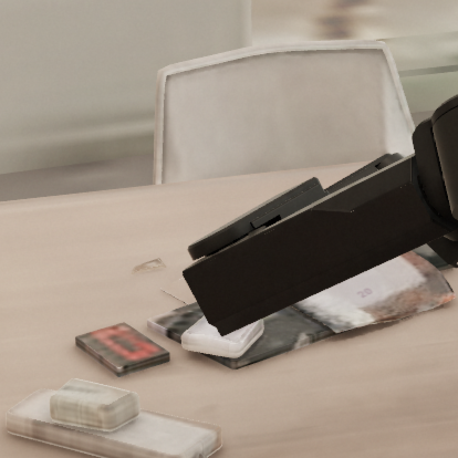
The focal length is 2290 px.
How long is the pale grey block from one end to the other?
Approximately 0.4ft
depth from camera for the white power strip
Approximately 8.7ft
